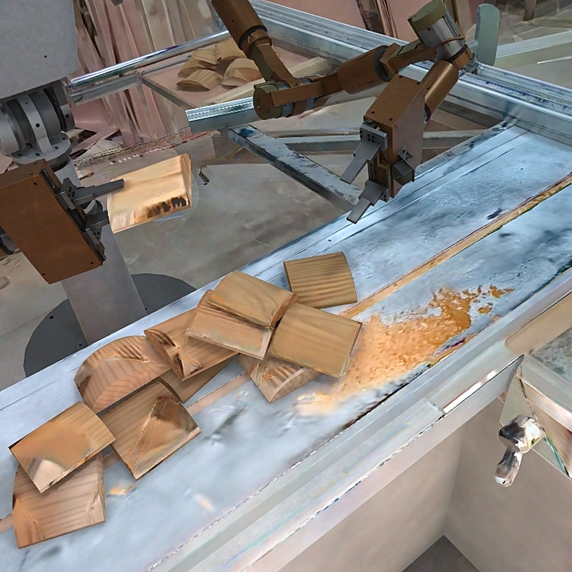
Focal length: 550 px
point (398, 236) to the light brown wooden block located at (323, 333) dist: 31.3 centimetres
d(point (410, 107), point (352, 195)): 48.3 centimetres
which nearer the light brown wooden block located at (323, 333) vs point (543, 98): the light brown wooden block located at (323, 333)
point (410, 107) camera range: 71.7 centimetres
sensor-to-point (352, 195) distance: 119.8 centimetres
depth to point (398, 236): 100.1 centimetres
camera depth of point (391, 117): 70.7 centimetres
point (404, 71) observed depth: 146.7 centimetres
